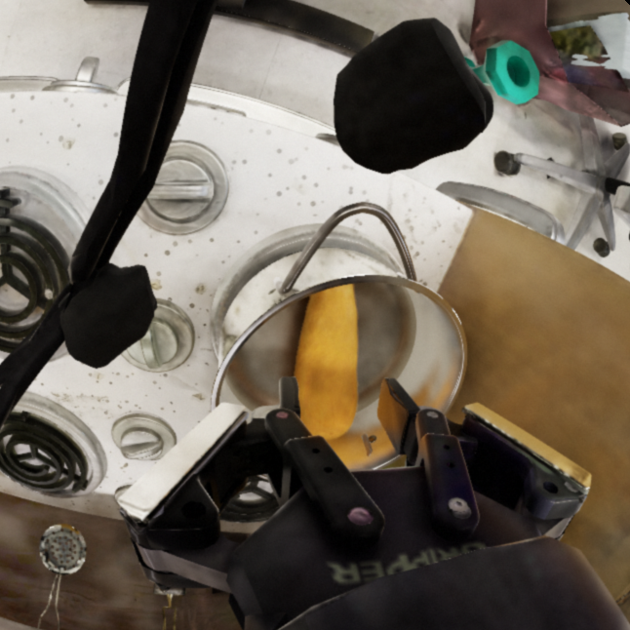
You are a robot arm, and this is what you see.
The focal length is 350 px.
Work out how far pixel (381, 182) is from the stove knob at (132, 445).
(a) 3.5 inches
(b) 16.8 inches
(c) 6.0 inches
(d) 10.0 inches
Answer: d
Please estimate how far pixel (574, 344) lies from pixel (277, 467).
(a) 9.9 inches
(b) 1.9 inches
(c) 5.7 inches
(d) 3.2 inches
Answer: c
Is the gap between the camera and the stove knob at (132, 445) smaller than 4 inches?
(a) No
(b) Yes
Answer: a
